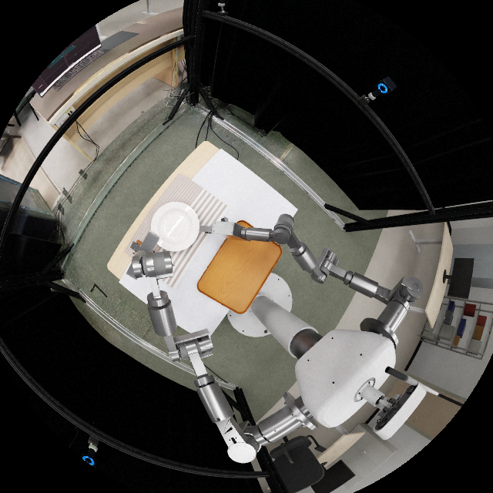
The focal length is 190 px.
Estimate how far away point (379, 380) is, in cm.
36.1
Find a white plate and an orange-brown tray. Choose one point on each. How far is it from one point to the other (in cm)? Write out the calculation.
White plate: pixel (179, 227), depth: about 76.4 cm
Orange-brown tray: pixel (243, 280), depth: about 83.8 cm
Difference across the image: about 36.3 cm
Depth difference = 83.8 - 76.4 = 7.4 cm
Straight-line distance = sqrt(difference across the image^2 + depth difference^2) = sqrt(36.3^2 + 7.4^2) = 37.0 cm
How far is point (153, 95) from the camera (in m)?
1.326
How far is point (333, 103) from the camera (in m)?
0.898
